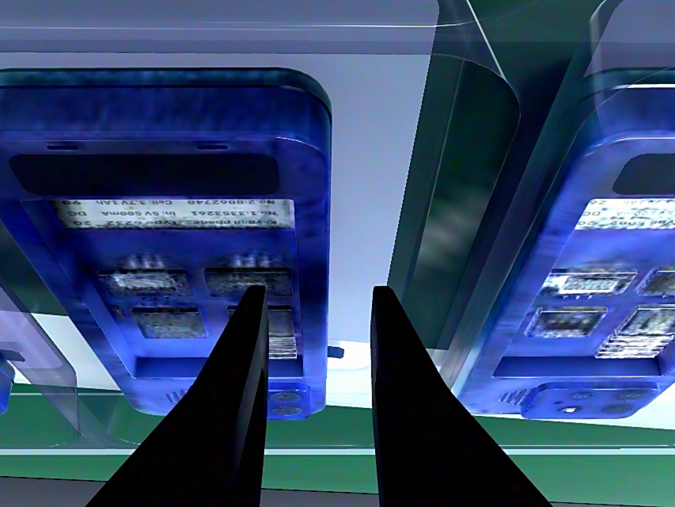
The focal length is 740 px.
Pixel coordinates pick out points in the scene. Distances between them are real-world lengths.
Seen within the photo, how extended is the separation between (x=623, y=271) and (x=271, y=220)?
2.80 inches

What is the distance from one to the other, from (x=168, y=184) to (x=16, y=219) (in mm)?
28

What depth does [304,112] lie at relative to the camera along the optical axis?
105 millimetres

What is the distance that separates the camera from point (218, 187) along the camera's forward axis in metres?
0.112

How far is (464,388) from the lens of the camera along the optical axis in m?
0.195

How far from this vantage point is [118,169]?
0.108 meters

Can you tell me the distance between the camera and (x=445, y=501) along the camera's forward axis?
0.281 ft

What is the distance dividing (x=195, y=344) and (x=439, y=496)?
0.105m

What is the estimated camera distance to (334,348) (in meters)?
0.202

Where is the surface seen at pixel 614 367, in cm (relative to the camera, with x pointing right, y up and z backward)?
(7.0, -2.9, -18.9)

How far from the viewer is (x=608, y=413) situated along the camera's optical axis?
0.207 meters

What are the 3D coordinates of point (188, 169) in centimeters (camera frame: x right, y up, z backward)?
(-2.2, 1.2, -10.8)

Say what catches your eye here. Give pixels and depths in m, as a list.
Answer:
- blue phone [185,210]: 0.128 m

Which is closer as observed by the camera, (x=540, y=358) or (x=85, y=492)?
(x=540, y=358)

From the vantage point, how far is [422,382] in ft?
0.353

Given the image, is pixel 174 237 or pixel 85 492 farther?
pixel 85 492

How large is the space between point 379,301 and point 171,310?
5.4 centimetres

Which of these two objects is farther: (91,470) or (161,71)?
(91,470)
